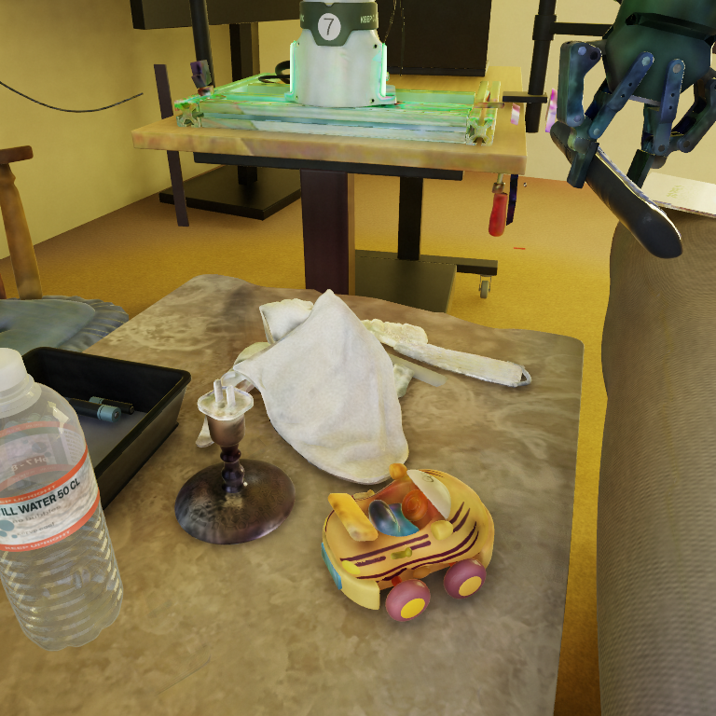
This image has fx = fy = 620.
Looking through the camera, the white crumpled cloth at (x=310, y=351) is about 22.7 inches away.
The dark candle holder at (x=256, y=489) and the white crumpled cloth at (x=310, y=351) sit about 5.7 inches from each other.
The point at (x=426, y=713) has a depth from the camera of 14.0 inches.
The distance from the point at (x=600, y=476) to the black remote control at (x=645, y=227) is 6.9 inches.
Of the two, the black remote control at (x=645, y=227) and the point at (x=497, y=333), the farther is the point at (x=497, y=333).
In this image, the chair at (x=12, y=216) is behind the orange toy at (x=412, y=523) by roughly 23.2 inches.
